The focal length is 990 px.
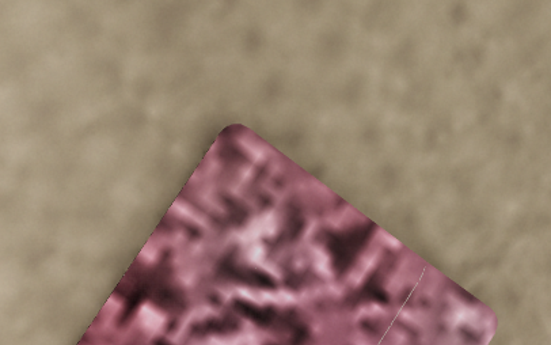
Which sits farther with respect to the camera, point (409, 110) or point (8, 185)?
point (409, 110)

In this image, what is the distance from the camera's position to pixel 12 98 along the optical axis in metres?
0.141

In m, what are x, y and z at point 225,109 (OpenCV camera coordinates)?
(-0.008, -0.010, 0.152)

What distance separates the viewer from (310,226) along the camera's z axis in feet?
0.510

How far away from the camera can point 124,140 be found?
0.147 m

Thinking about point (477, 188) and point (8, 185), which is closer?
point (8, 185)

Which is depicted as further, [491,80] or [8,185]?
[491,80]

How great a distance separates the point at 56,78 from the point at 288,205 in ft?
0.130

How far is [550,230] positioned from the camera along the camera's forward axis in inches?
6.83

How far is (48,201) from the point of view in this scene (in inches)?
5.66

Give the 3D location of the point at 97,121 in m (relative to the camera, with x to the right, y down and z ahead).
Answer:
(-0.026, -0.007, 0.146)

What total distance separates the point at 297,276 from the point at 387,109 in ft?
0.101

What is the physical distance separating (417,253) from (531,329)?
0.027 m

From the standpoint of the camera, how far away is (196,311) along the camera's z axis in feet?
0.492

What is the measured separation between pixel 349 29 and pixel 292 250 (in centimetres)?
3.6

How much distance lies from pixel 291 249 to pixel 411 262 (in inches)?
0.84

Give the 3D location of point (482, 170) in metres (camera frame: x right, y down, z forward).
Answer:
(0.035, 0.000, 0.168)

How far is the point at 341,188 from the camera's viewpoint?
0.523ft

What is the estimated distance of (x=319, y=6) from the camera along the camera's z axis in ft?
0.514

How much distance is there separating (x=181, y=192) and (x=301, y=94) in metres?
0.025

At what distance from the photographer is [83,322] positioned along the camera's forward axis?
5.76 inches
